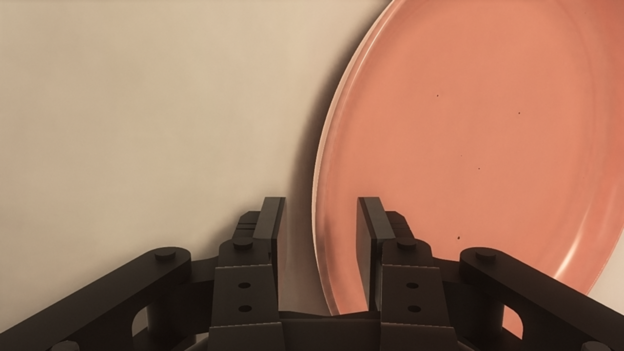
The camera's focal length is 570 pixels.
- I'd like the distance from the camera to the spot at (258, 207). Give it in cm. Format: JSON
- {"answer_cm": 20.8}
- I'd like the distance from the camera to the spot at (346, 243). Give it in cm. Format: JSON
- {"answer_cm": 22.9}
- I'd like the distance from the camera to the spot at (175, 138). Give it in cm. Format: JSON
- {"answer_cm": 18.5}
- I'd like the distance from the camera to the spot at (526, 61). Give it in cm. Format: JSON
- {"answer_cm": 25.9}
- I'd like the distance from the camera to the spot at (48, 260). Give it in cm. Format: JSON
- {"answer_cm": 17.3}
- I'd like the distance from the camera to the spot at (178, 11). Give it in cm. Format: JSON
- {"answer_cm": 17.5}
